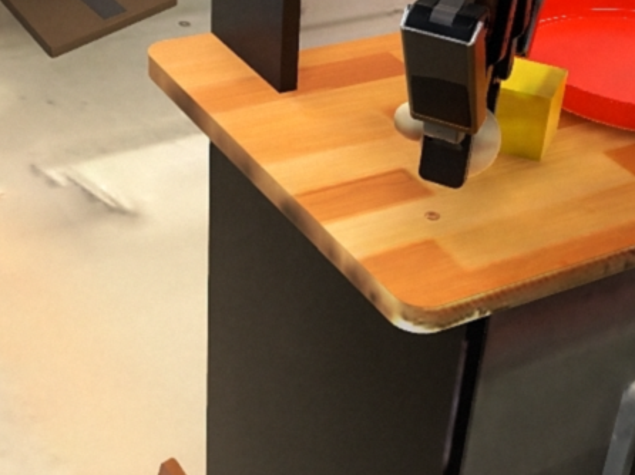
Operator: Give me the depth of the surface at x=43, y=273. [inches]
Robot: 57.7
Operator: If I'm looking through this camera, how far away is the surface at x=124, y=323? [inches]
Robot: 54.9
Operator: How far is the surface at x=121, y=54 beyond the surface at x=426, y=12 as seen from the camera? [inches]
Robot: 59.0
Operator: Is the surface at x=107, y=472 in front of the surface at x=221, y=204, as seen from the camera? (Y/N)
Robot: N
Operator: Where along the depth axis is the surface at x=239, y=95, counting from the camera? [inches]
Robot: 26.8
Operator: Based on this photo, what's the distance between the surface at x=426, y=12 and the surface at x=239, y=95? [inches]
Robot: 8.8
